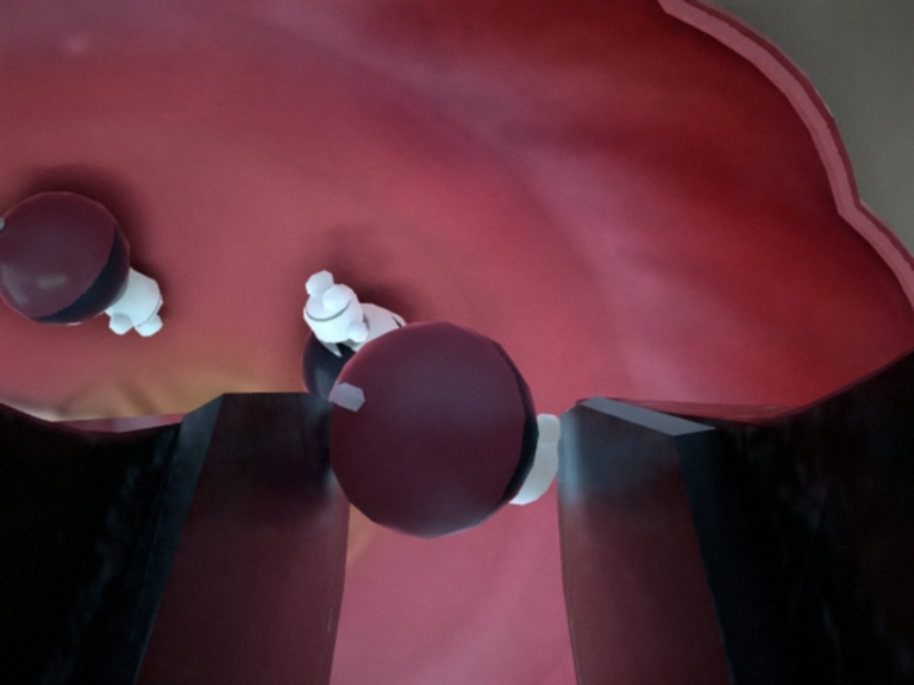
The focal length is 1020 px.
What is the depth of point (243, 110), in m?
0.158
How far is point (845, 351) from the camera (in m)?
0.137
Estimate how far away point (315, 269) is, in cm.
17.4
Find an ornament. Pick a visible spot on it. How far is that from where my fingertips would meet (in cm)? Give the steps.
Where the fingertips would meet: pixel (445, 390), depth ≈ 10.6 cm
Ornament: pixel (419, 414), depth ≈ 9.0 cm
Forward = object depth - fingertip depth = 9.0 - 10.6 = -1.6 cm
Right of the fingertips ≈ -0.2 cm
Down from the fingertips ≈ 0.1 cm
Total distance = sqrt(forward^2 + right^2 + down^2) = sqrt((-1.6)^2 + (-0.2)^2 + 0.1^2) = 1.6 cm
